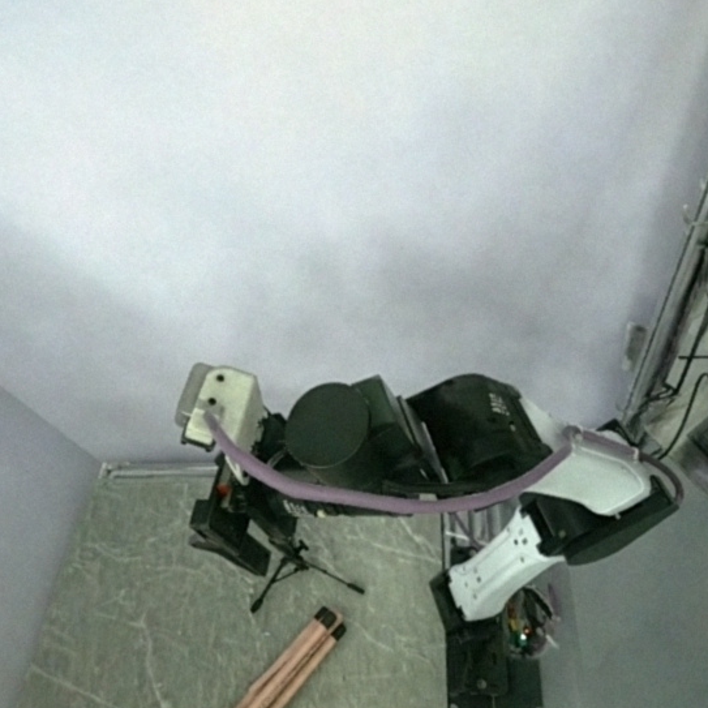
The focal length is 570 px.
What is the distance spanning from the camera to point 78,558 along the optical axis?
1.06m

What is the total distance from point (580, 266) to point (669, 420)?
206 mm

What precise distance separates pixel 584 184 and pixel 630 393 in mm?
353

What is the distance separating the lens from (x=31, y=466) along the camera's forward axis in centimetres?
100.9

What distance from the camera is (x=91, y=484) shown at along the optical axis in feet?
3.76

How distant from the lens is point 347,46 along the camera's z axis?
484 mm

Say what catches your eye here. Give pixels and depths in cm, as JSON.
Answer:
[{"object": "black microphone stand", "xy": [291, 549], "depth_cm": 88.6}]

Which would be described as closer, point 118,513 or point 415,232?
point 415,232

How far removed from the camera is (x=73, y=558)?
105.9 centimetres

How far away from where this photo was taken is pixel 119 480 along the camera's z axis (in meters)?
1.14

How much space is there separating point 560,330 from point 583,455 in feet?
1.25

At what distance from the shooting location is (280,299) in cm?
75.3

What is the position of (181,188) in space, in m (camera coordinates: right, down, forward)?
(-0.187, -0.179, 0.607)

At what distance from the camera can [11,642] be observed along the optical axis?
94.1 centimetres

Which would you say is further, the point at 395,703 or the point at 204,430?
the point at 395,703

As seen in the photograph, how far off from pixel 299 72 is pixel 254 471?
38.0cm

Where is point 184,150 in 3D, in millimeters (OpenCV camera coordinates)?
(-172, -206, 568)

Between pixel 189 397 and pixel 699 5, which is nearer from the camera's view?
pixel 189 397
